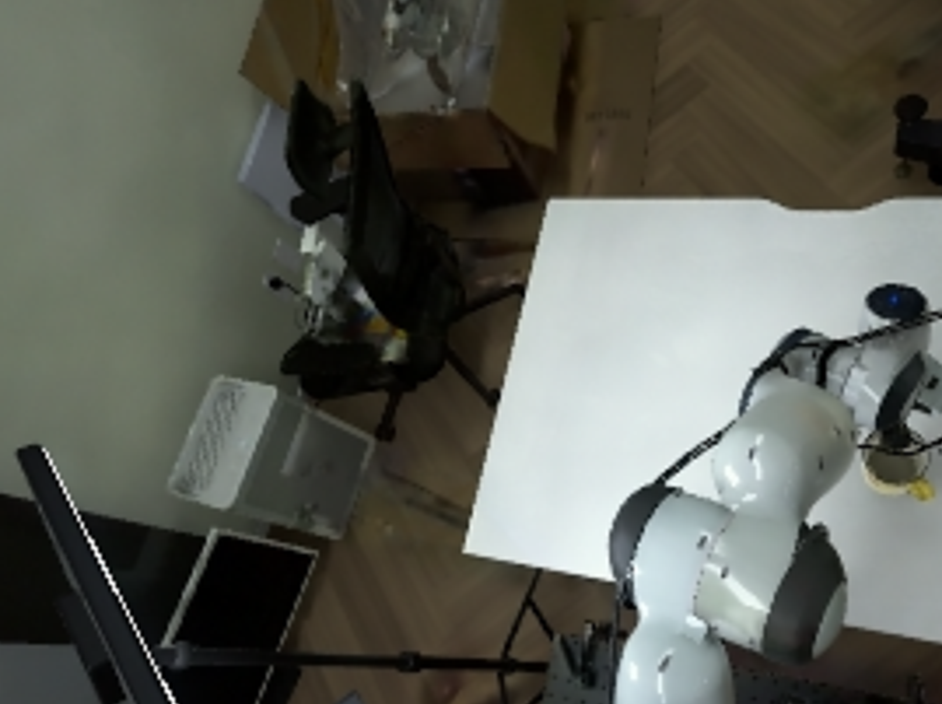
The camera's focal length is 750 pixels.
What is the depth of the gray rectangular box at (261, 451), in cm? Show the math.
True span: about 53.0 cm
Edge pixels: (189, 431), (360, 480)
Apparent span = sqrt((360 - 189)^2 + (480 - 431)^2) = 178 px
Distance = focal length * true span / apparent span = 750 * 53.0 / 178 = 223.3 cm
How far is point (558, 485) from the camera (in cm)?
145.5
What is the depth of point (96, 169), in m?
1.887
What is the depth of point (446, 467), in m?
2.389
